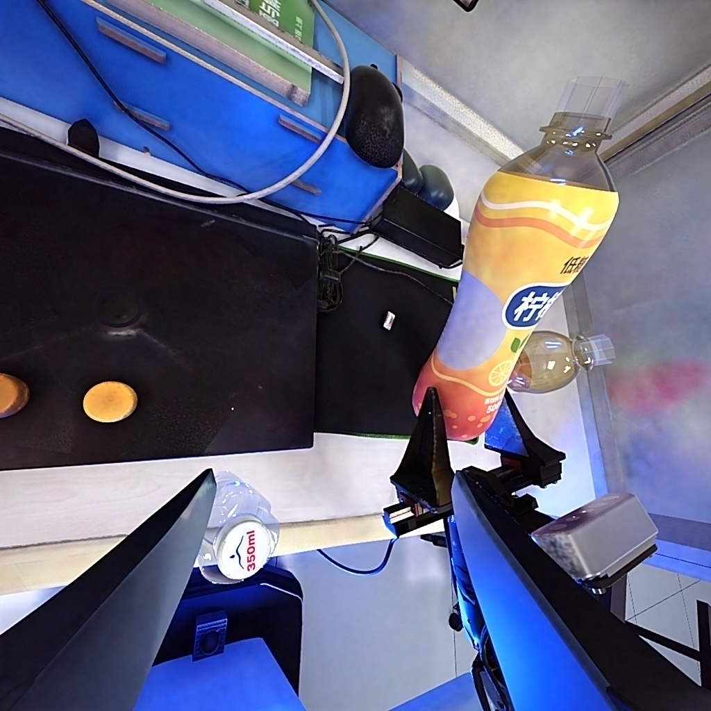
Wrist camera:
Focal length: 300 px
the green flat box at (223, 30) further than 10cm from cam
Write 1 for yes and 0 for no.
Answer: 1
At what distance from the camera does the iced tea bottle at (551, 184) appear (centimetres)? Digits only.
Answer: 14.0
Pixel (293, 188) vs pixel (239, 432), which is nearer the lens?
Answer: pixel (239, 432)
